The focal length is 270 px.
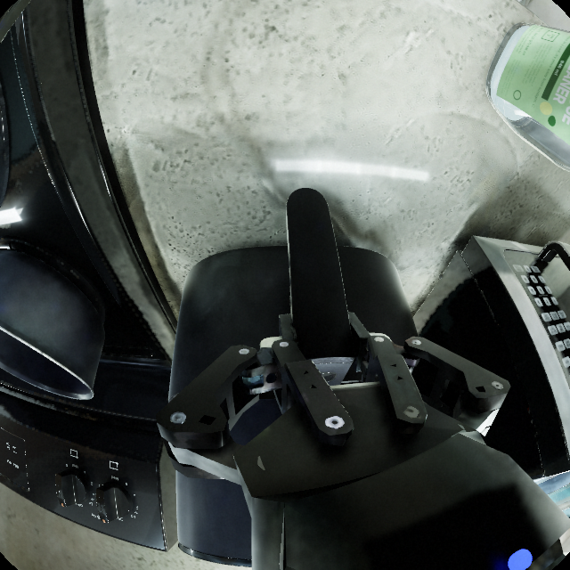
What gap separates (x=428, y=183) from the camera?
221 millimetres

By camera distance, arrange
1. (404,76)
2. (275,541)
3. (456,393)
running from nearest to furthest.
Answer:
(275,541) < (456,393) < (404,76)

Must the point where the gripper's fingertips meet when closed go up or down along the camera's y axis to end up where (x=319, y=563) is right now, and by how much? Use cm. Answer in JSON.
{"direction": "down", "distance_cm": 1.6}

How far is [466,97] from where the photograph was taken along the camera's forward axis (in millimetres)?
151

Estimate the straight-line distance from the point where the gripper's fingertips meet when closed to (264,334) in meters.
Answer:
0.046

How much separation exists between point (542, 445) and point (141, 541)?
1.519ft

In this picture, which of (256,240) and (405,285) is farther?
(405,285)

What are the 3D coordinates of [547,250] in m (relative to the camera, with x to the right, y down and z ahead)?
(0.310, -0.041, 0.209)

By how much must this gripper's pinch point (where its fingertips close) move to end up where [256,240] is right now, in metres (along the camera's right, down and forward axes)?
(-0.049, -0.073, 0.101)

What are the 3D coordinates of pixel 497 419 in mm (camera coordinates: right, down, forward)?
(210, 133, 185)

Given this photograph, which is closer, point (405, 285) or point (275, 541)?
point (275, 541)

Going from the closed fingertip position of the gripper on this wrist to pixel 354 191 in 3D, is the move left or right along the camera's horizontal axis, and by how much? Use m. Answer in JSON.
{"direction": "right", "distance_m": 0.043}

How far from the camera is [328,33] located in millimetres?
125

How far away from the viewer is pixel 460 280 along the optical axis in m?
0.268

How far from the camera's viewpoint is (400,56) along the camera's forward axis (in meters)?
0.134

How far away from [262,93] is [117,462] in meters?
0.433

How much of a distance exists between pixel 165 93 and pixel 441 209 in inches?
11.00

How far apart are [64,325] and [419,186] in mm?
348

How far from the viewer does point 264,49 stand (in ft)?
0.440

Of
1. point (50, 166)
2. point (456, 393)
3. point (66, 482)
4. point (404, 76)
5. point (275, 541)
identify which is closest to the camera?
point (275, 541)

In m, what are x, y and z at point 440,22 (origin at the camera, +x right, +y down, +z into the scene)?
(0.115, -0.193, 0.105)

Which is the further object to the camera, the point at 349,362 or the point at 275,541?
the point at 349,362

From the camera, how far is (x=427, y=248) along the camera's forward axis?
29.0 cm

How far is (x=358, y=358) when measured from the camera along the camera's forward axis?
0.445 feet

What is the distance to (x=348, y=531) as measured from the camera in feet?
0.093

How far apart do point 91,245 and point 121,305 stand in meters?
0.084

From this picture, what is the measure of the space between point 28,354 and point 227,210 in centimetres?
33.7
